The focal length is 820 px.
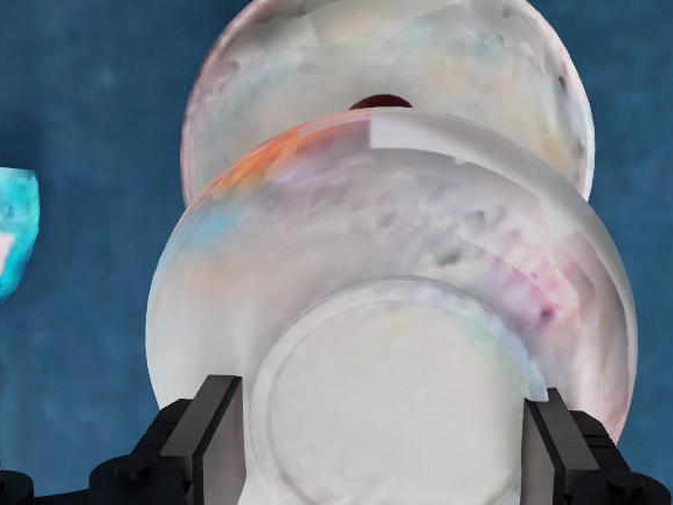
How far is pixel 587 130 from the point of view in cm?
22.8

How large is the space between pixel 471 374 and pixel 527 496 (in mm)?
22

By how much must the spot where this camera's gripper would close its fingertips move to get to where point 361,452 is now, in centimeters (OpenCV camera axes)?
(-0.3, 0.2, -0.6)

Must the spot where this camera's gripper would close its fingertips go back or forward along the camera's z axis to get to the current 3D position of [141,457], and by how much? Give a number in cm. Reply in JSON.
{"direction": "back", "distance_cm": 3.9}

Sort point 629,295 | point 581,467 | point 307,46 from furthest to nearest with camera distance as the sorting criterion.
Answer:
1. point 307,46
2. point 629,295
3. point 581,467

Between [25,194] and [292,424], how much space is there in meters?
0.16

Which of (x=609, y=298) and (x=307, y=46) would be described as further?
(x=307, y=46)

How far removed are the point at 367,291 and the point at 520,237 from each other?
32 millimetres

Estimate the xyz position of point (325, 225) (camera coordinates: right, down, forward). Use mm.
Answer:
(-2, -5, 149)

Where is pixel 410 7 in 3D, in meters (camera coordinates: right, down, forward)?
(0.023, -0.076, 0.254)

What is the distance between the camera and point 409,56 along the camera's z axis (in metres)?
0.27

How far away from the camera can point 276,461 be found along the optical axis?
14.9cm

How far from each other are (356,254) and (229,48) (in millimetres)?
115

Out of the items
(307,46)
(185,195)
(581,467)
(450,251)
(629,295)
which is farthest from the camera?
(307,46)

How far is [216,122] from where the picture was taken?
25.1 centimetres

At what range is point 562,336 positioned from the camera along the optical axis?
5.82 inches

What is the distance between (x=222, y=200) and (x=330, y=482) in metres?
0.06

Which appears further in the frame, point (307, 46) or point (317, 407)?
point (307, 46)

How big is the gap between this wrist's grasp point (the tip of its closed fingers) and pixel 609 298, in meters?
0.05

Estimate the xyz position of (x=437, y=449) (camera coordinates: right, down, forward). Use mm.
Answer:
(18, 35, 147)

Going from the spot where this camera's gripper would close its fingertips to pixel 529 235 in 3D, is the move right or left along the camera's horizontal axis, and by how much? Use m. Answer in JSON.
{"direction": "right", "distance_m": 0.028}

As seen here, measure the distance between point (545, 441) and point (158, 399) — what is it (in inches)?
3.58

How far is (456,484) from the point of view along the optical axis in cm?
14.8

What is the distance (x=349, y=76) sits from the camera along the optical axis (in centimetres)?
27.6

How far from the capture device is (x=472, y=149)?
6.47 inches

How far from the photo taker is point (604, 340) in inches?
6.06

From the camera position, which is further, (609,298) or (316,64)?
(316,64)
